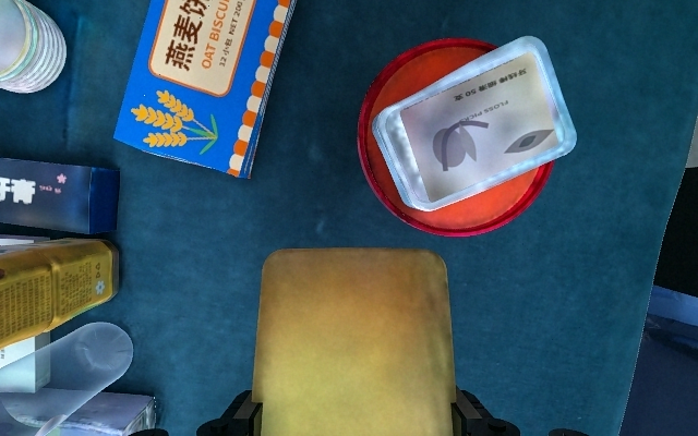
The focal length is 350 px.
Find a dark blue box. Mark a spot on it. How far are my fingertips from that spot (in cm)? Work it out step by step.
Where the fingertips would meet: at (355, 403), depth: about 14.1 cm
Dark blue box: at (88, 206), depth: about 27.8 cm
Ahead = object depth - fingertip depth = 27.8 - 14.1 = 13.7 cm
Right of the fingertips: about -20.9 cm
Down from the fingertips: about -8.4 cm
Total distance = sqrt(ahead^2 + right^2 + down^2) = sqrt(13.7^2 + (-20.9)^2 + (-8.4)^2) = 26.4 cm
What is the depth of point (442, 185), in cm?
17.7
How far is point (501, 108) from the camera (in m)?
0.17
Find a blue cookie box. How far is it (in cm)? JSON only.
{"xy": [213, 70], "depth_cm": 26.2}
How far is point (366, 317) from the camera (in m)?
0.12
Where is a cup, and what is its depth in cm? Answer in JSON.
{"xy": [40, 37], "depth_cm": 27.5}
